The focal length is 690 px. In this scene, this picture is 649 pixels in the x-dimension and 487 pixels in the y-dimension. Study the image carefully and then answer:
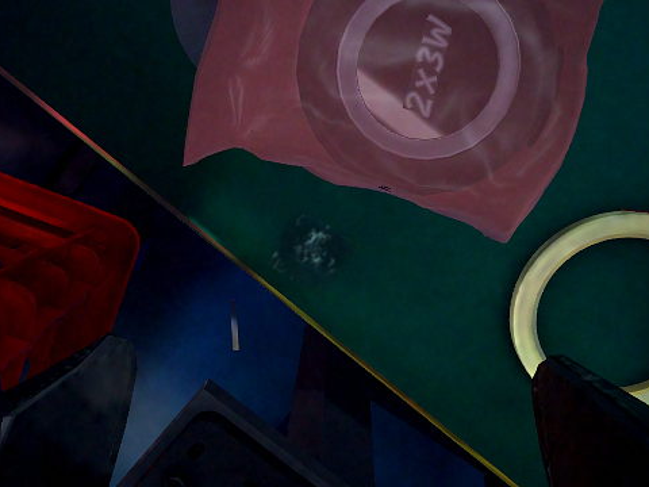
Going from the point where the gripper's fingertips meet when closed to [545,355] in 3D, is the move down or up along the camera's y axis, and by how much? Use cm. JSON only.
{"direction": "down", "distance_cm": 3.3}

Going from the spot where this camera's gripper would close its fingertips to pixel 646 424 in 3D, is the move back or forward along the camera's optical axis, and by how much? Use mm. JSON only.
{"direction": "back", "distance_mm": 39}

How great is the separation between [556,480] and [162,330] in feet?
3.494

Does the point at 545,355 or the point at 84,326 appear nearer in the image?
the point at 545,355

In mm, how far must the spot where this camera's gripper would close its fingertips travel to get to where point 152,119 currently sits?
204

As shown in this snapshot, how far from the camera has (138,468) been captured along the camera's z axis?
0.340 metres

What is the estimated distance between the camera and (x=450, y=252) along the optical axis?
326mm

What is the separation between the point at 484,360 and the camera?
1.111ft

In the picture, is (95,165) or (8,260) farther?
(95,165)

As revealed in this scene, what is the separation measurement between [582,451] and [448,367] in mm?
220

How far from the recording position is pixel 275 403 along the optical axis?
1174mm

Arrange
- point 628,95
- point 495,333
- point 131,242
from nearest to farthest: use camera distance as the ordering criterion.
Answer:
point 628,95, point 495,333, point 131,242

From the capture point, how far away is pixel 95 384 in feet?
0.414

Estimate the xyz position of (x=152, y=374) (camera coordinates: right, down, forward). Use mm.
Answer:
(-292, 221, 1168)

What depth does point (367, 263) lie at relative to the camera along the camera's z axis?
32.9 centimetres

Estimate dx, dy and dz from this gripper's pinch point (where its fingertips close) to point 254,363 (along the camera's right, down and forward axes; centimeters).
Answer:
(-11.7, 17.9, 101.2)

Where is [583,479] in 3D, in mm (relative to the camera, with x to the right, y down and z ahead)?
(45, 41, 122)

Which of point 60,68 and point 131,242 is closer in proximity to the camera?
point 60,68

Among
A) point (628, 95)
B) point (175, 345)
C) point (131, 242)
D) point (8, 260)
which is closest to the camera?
point (628, 95)

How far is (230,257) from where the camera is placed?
13.01 inches

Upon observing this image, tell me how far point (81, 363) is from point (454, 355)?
0.240 m

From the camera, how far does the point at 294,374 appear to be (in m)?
1.159

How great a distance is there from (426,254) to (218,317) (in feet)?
2.788

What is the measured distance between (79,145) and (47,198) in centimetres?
50.9

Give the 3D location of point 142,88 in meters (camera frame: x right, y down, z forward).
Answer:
(-0.082, -0.070, 0.312)

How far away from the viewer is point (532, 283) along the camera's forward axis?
321 millimetres

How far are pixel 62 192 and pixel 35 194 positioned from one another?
0.368 feet
